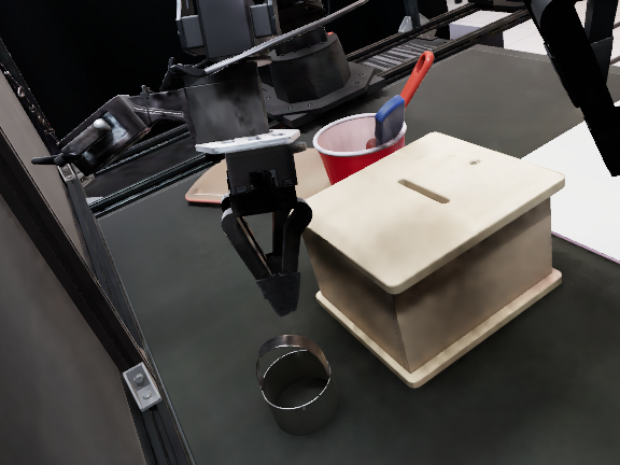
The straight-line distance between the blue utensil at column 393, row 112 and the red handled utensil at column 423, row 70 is 7.1 centimeters.
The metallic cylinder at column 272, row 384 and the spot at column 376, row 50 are 87.1 centimeters apart.
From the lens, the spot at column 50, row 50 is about 86.8 centimeters away.
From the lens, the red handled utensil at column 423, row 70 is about 51.4 centimeters away.
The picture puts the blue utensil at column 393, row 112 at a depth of 47.7 centimeters.
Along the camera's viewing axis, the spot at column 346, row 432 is 39.4 centimeters out.
